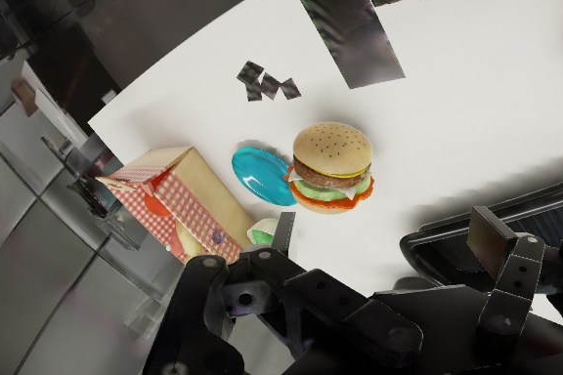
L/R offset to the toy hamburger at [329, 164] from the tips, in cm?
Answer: For the toy hamburger at [329, 164]: 2.5cm left.
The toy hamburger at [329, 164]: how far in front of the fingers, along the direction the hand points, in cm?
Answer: Close to 9.3cm.
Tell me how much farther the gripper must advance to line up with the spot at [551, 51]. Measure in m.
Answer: 0.035m in the pointing direction.
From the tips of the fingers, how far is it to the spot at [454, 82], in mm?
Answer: Approximately 124mm.
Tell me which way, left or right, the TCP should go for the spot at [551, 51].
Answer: Right, judging by the image.
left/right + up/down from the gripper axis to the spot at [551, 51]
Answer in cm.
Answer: Shift 12.1cm right and 9.4cm up.
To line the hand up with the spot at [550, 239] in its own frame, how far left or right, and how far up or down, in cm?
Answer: The gripper should go 21.0cm right and 8.7cm down.
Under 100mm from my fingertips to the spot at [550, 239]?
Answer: No
